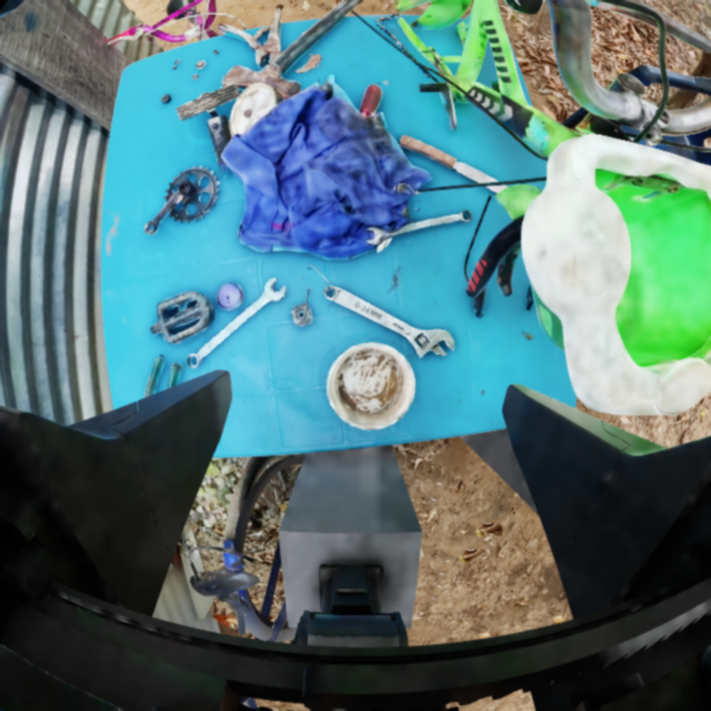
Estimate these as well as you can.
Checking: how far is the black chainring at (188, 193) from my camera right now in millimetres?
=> around 459 mm
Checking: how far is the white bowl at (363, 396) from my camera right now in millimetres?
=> around 499 mm
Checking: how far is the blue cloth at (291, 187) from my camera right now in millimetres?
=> around 441 mm
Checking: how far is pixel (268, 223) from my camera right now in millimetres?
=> around 459 mm
